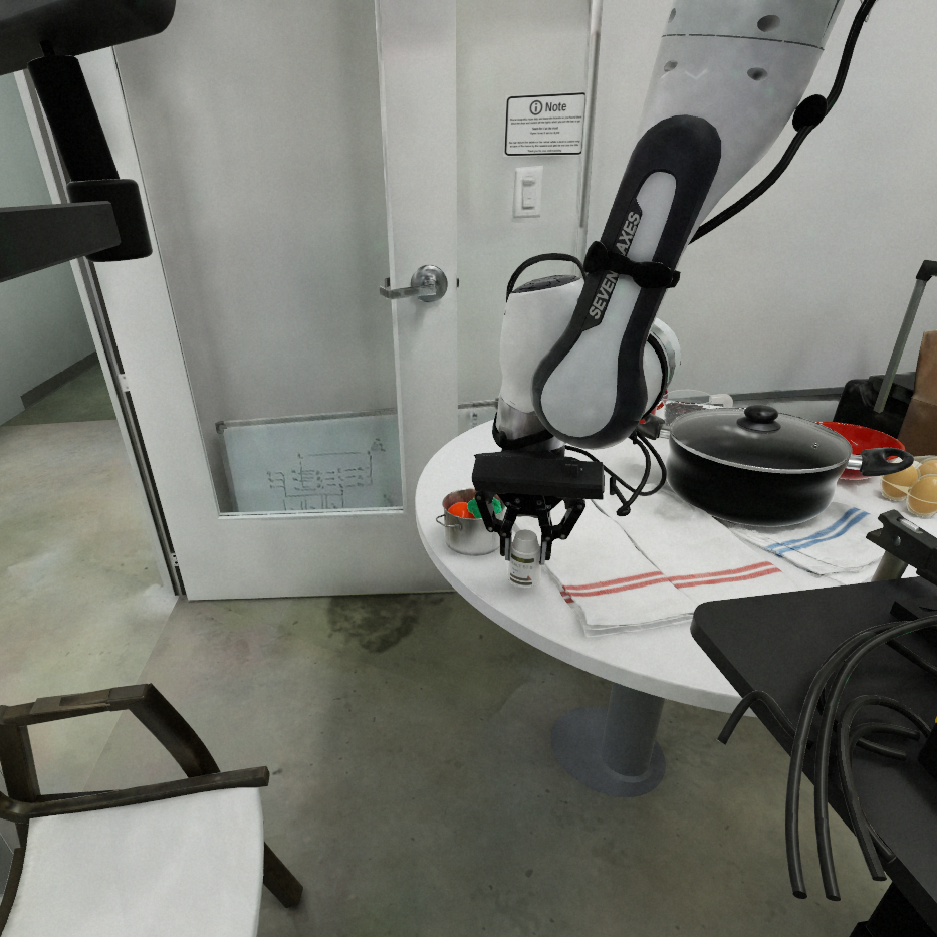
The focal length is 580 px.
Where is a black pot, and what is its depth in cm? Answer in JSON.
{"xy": [703, 480], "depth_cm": 88.4}
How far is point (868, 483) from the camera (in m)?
0.98
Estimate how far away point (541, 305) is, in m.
0.57
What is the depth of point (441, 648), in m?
1.66
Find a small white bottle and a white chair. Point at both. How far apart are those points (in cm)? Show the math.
Small white bottle: pixel (529, 546), depth ≈ 73.6 cm
White chair: pixel (122, 873), depth ≈ 80.9 cm
Difference in the image plane ≈ 71.9 cm
Depth difference = 80.9 - 73.6 = 7.3 cm
Straight-line distance = sqrt(difference in the image plane^2 + depth difference^2) = sqrt(71.9^2 + 7.3^2) = 72.3 cm
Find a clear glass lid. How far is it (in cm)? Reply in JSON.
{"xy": [795, 437], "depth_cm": 86.2}
